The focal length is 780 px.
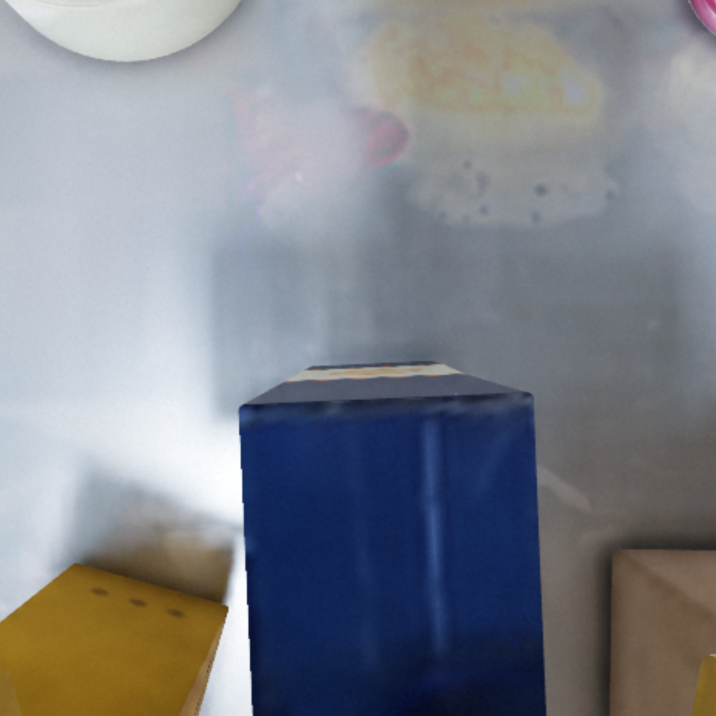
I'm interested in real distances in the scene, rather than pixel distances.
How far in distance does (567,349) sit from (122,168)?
6.65 inches

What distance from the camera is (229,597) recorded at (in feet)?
0.905

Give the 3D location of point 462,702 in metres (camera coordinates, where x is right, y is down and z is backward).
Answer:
(0.015, 0.051, -0.114)

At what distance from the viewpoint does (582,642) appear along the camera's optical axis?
27.7 cm

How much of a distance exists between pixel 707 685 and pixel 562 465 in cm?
18.9

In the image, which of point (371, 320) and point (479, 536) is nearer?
point (479, 536)

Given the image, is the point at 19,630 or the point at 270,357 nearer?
the point at 19,630

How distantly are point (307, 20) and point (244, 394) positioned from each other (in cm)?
13.3

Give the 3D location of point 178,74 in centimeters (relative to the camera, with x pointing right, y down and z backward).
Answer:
(-6.3, -9.9, -27.2)

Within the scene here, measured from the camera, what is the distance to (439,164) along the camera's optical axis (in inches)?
10.76

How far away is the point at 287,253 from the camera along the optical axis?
274mm

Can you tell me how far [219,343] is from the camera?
0.900 feet

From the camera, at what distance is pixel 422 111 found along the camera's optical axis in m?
0.273

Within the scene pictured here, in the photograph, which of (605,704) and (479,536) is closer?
(479,536)

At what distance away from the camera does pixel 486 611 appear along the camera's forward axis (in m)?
0.114

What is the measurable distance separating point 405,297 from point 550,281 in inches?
2.03

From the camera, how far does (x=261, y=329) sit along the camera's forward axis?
0.899ft
